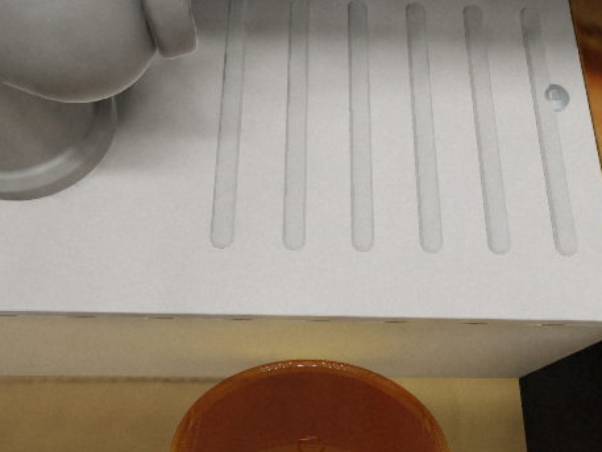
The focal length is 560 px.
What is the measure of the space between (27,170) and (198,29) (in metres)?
0.070

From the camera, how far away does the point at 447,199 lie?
0.526 ft

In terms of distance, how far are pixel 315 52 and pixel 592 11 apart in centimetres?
9.6

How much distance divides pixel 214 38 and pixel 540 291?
0.125 meters

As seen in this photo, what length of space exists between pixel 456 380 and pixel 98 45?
0.186 meters

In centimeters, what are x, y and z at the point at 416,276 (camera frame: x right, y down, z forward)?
(3.2, 1.4, 15.1)

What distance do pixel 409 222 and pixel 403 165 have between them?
1.8cm

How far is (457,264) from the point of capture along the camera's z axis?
6.01 inches

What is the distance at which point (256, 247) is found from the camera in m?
0.154

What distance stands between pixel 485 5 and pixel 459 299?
0.103m

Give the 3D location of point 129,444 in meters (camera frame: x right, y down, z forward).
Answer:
(-0.068, 0.088, 0.223)

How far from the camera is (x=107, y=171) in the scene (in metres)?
0.162

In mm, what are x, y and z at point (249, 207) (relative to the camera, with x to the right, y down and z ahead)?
(-14, -5, 158)

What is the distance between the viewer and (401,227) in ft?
0.514

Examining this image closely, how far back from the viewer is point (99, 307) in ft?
0.481

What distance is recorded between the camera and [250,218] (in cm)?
15.7

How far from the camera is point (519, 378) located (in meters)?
0.228

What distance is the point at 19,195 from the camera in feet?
0.506
